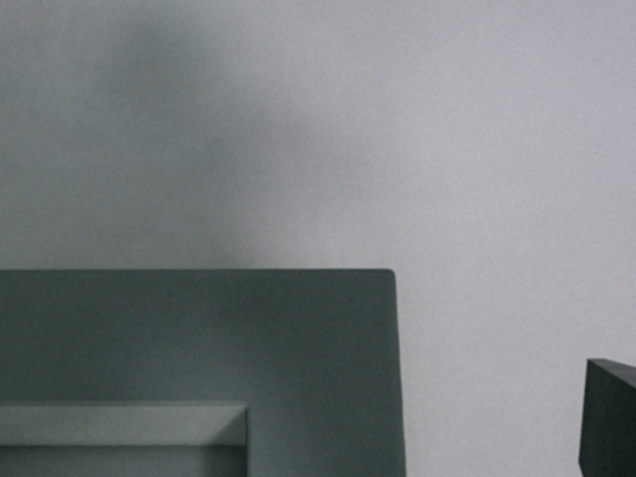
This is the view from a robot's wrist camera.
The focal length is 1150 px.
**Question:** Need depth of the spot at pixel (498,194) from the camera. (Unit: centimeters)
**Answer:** 25.3

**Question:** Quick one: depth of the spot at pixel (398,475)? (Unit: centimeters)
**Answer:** 13.8

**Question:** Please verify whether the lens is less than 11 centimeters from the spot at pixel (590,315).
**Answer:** no

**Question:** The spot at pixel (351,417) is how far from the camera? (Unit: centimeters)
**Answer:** 14.2

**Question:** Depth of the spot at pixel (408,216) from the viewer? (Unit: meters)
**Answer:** 0.250

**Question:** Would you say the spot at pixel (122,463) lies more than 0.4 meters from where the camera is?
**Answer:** no

